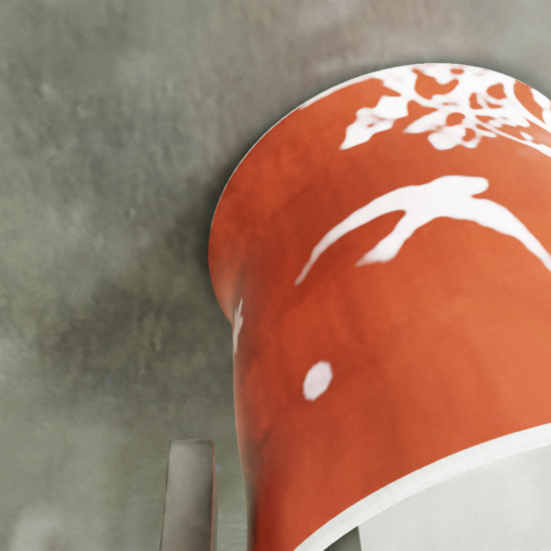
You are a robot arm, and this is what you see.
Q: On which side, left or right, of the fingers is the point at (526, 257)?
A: right
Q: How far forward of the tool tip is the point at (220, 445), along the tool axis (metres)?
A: 0.064 m
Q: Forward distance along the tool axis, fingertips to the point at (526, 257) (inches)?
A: 0.2 in
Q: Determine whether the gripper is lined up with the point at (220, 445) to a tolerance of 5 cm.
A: no
